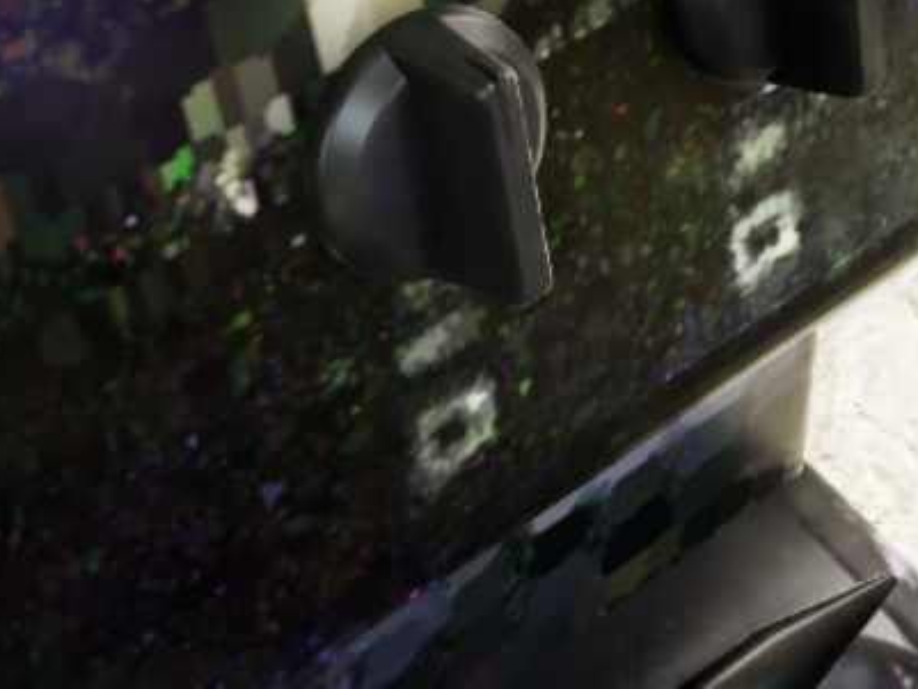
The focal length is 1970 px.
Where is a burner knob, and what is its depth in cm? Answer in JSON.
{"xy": [406, 120], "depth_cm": 28.8}
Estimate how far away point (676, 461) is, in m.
0.462
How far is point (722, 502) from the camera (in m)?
0.488
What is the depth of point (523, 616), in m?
0.455
